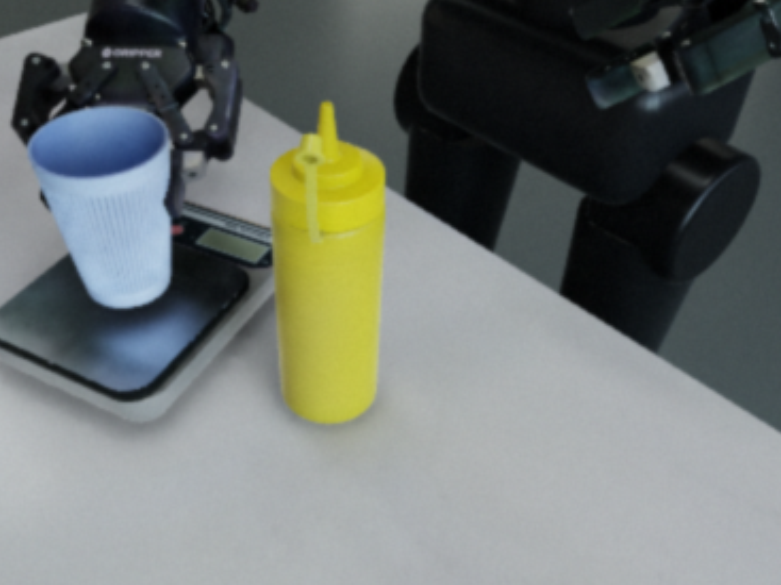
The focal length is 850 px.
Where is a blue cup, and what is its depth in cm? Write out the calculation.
Location: (109, 194)
Opposite edges: (98, 106), (98, 302)
Span in the image = 302 - 106 = 196 px
Real span ≈ 12.1 cm
Depth = focal length * real span / span in the image = 850 * 12.1 / 196 = 52.5 cm
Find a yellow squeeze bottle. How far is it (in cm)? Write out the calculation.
Location: (337, 371)
Opposite edges: (277, 313), (380, 313)
Span in the image = 380 - 277 = 103 px
Real span ≈ 6.0 cm
Depth = focal length * real span / span in the image = 850 * 6.0 / 103 = 49.5 cm
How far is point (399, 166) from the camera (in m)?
2.15
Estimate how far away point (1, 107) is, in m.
0.86
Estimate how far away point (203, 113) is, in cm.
84.0
